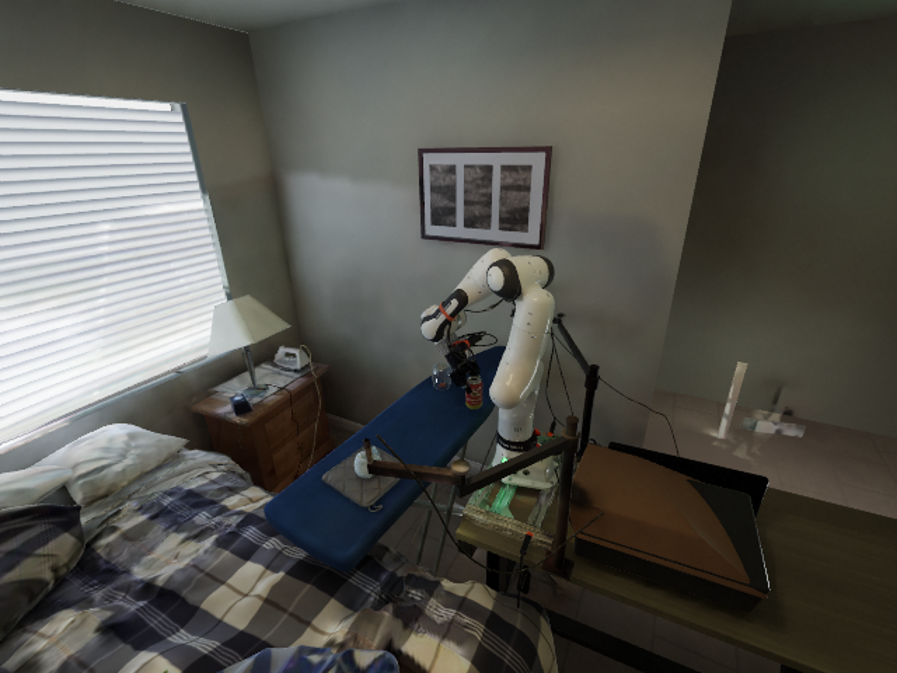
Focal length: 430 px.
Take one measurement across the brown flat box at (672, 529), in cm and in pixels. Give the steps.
Physical size ≈ 36.0 cm
Opposite edges: (660, 583), (688, 458)
Apparent size = √((688 - 660)² + (583 - 458)²) = 128 px
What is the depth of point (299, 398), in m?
2.458
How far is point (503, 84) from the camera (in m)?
1.764
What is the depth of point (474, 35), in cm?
174.9
